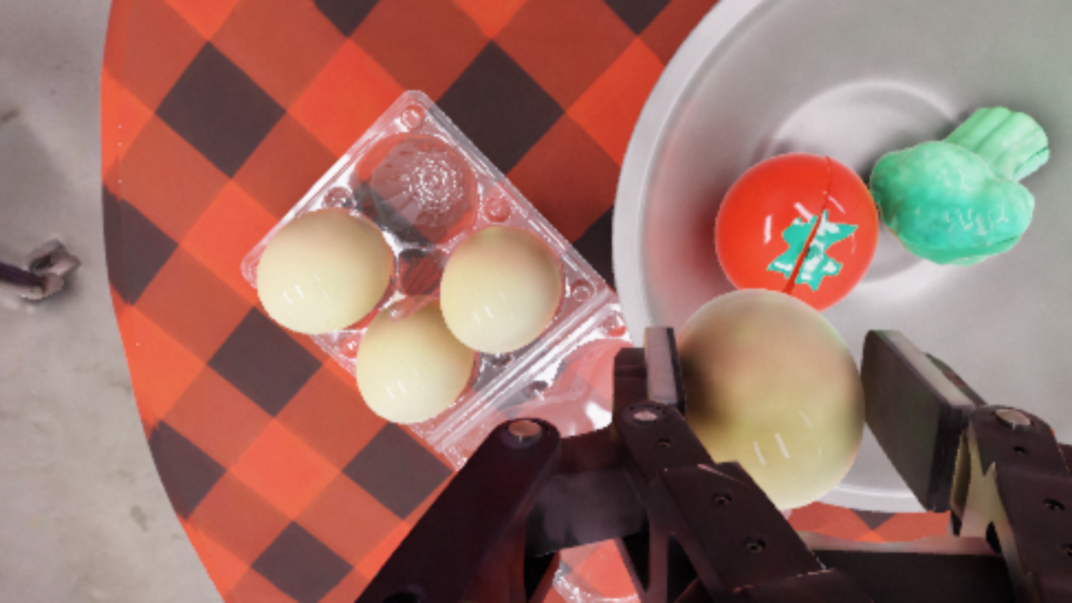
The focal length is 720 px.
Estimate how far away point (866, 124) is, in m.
0.28
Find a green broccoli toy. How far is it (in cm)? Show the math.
Location: (936, 174)
Edge pixels: (887, 225), (1031, 156)
Span in the image = sqrt((1031 - 887)**2 + (225 - 156)**2) = 160 px
Actual span ~ 5.5 cm
Distance from the camera = focal length * actual span / span in the image = 720 * 5.5 / 160 = 24.8 cm
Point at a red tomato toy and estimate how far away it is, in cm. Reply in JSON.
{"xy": [835, 240], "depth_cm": 25.2}
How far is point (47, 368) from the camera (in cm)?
121.7
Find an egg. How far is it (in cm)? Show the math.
Location: (333, 260)
Edge pixels: (290, 330), (356, 215)
Span in the image = sqrt((356 - 290)**2 + (330 - 215)**2) = 133 px
Actual span ~ 4.9 cm
Distance from the camera = focal length * actual span / span in the image = 720 * 4.9 / 133 = 26.5 cm
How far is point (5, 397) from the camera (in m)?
1.24
